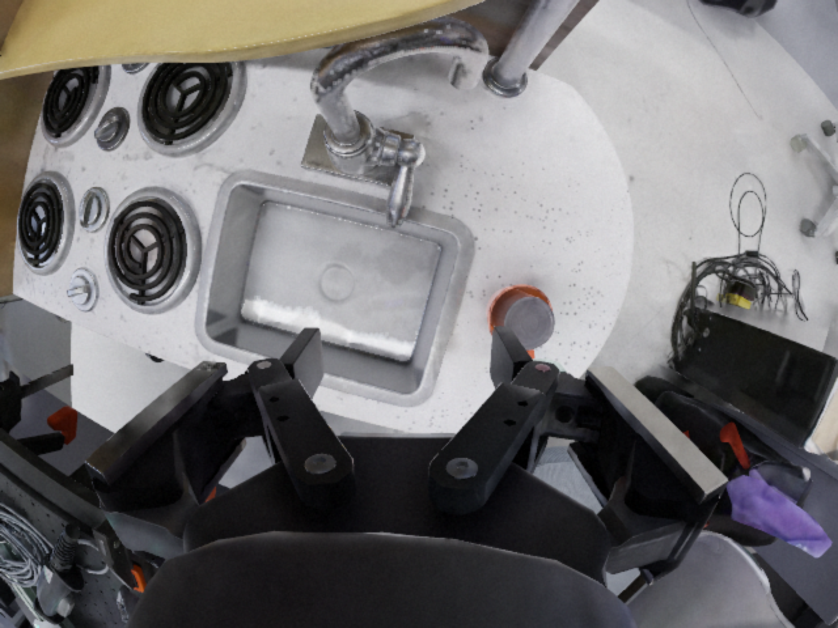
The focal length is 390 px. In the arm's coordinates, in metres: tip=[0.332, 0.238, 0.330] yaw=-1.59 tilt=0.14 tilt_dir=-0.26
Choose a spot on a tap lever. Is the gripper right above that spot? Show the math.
Tap lever: at (403, 181)
Going straight down, the gripper lands at: (406, 285)
Gap right in the image ≈ -0.002 m
Gap up in the image ≈ 0.095 m
Image right, in the arm's axes = (cos(yaw), sin(yaw)) = (cos(-1.59), sin(-1.59)) = (-0.019, -1.000)
Image up, in the arm's axes = (-sin(yaw), cos(yaw)) = (1.000, -0.019)
Move = gap right × image right + gap up × image up = -0.002 × (-0.019, -1.000) + 0.095 × (1.000, -0.019) = (0.095, 0.000) m
New position = tip + move = (0.332, 0.238) + (0.095, 0.000) = (0.427, 0.238) m
Length of the move = √(0.095² + 0.000²) = 0.095 m
Lined up (within 0.02 m)? 0.095 ≥ 0.02, so no
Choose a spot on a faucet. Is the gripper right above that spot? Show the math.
Faucet: at (345, 130)
Going straight down, the gripper lands at: (406, 285)
Gap right in the image ≈ -0.039 m
Gap up in the image ≈ 0.119 m
Image right, in the arm's axes = (cos(yaw), sin(yaw)) = (cos(-1.59), sin(-1.59)) = (-0.019, -1.000)
Image up, in the arm's axes = (-sin(yaw), cos(yaw)) = (1.000, -0.019)
Move = gap right × image right + gap up × image up = -0.039 × (-0.019, -1.000) + 0.119 × (1.000, -0.019) = (0.120, 0.037) m
New position = tip + move = (0.332, 0.238) + (0.120, 0.037) = (0.452, 0.275) m
Length of the move = √(0.120² + 0.037²) = 0.126 m
Lined up (within 0.02 m)? 0.126 ≥ 0.02, so no
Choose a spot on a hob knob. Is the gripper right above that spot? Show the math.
Hob knob: at (114, 121)
Going straight down, the gripper lands at: (406, 285)
Gap right in the image ≈ -0.319 m
Gap up in the image ≈ 0.197 m
Image right, in the arm's axes = (cos(yaw), sin(yaw)) = (cos(-1.59), sin(-1.59)) = (-0.019, -1.000)
Image up, in the arm's axes = (-sin(yaw), cos(yaw)) = (1.000, -0.019)
Move = gap right × image right + gap up × image up = -0.319 × (-0.019, -1.000) + 0.197 × (1.000, -0.019) = (0.203, 0.315) m
New position = tip + move = (0.332, 0.238) + (0.203, 0.315) = (0.535, 0.553) m
Length of the move = √(0.203² + 0.315²) = 0.375 m
Lined up (within 0.02 m)? 0.375 ≥ 0.02, so no
